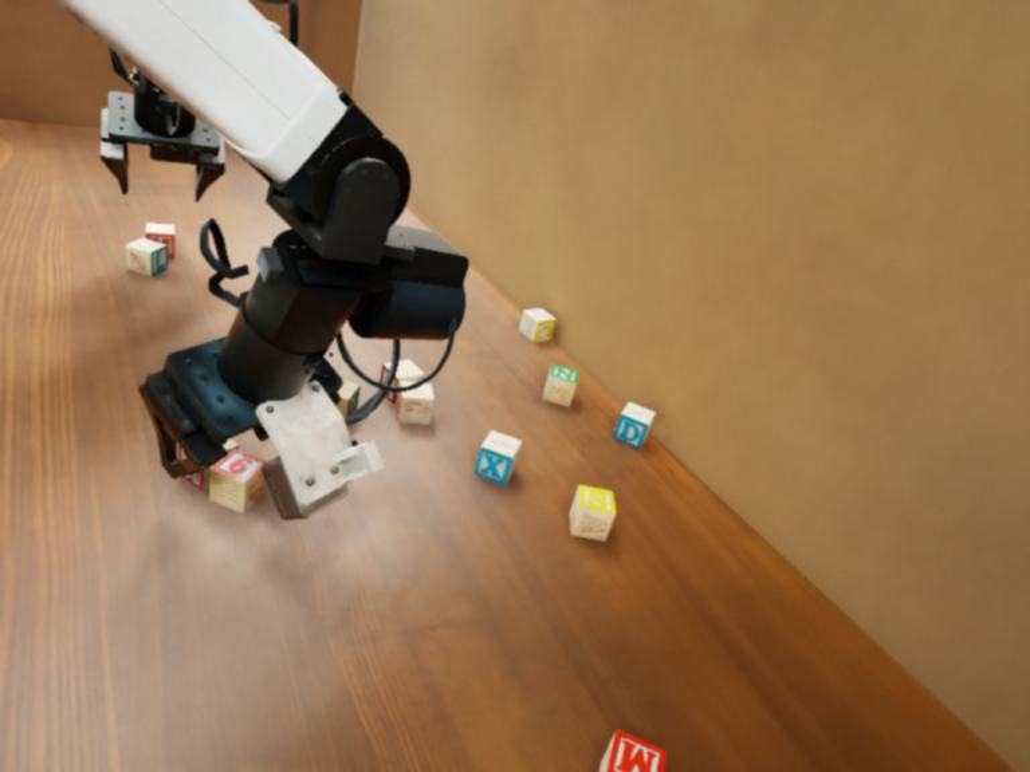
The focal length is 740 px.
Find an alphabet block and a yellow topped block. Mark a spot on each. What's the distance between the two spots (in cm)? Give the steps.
Alphabet block: at (502, 460), depth ≈ 62.9 cm
Yellow topped block: at (590, 523), depth ≈ 59.5 cm
Offset across the image ≈ 8.6 cm
Depth offset = 62.9 − 59.5 = 3.4 cm
Total distance = √(offset across the image² + depth offset²) = √(8.6² + 3.4²) = 9.2 cm
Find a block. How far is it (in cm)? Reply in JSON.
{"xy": [567, 379], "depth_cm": 76.7}
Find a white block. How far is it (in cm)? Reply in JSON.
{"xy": [542, 323], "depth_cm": 88.3}
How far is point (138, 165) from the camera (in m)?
1.11
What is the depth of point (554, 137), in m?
0.88
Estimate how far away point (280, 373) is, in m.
0.45
